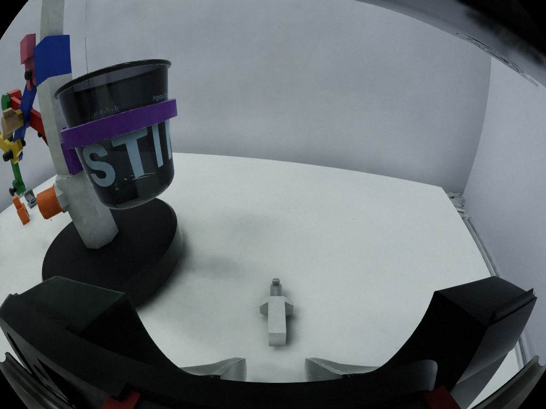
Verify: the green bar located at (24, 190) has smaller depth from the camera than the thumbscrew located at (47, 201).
nope
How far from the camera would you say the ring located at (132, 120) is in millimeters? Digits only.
98
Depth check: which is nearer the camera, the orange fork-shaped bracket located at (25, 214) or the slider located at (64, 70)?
slider
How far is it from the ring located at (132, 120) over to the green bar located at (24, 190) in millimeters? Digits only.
327
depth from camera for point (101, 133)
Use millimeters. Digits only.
89
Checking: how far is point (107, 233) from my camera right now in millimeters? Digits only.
182
